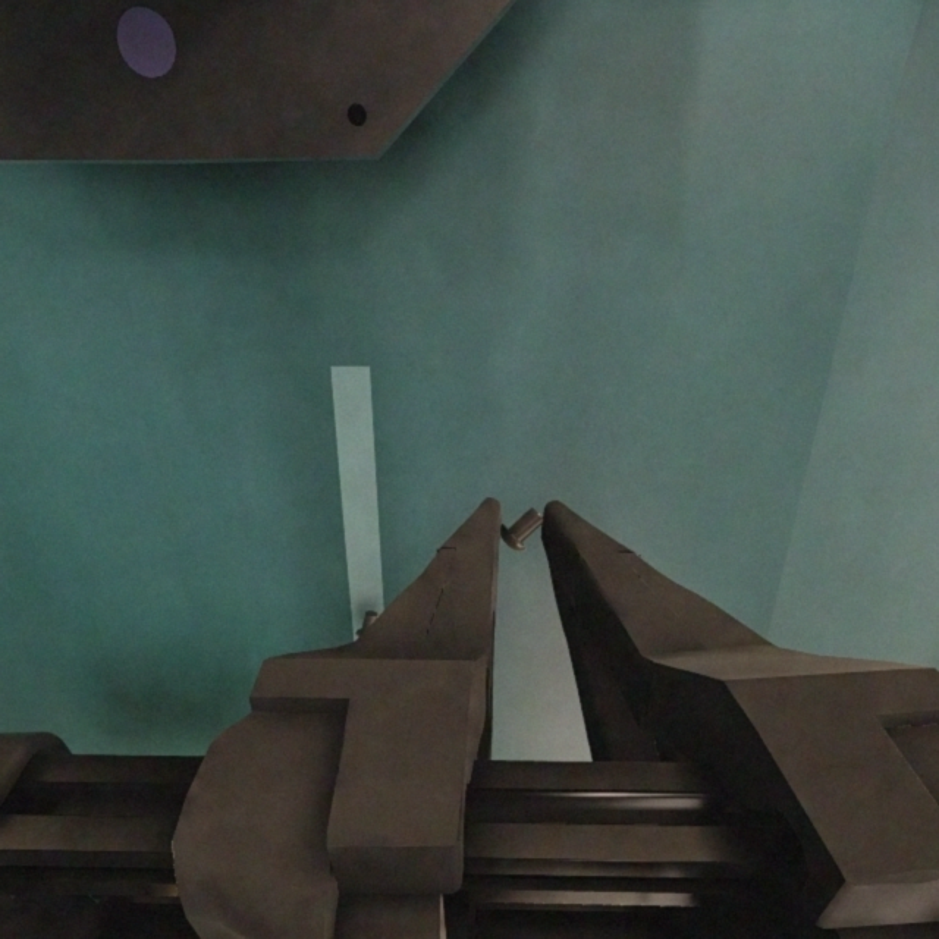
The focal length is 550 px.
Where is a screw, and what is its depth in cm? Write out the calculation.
Position in the image: (523, 525)
Edge pixels: (507, 544), (538, 512)
Size in the image = √((538 - 507)² + (544 - 512)²) = 45 px
True size ≈ 1.1 cm
Depth = focal length × true size / size in the image = 550 × 1.1 / 45 = 13.4 cm
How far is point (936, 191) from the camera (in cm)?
14.9
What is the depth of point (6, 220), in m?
0.152
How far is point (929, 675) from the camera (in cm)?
5.9
